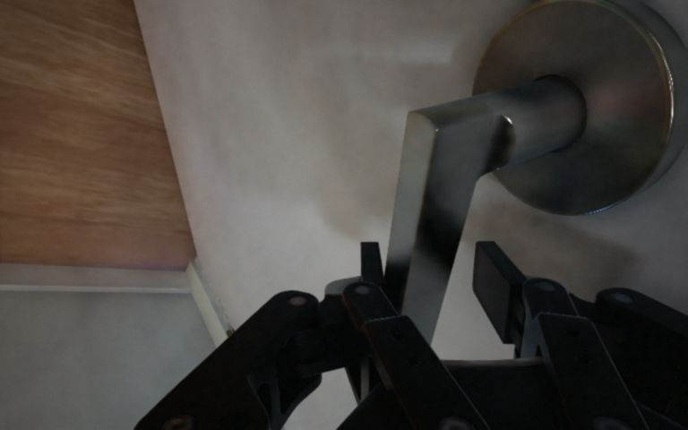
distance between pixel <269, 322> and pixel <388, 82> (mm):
148
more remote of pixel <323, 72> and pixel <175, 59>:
pixel <175, 59>
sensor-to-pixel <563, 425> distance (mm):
76
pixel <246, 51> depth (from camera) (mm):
374
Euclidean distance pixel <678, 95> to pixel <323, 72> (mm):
198
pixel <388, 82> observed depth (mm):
215
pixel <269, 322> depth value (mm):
108
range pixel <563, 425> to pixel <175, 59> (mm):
703
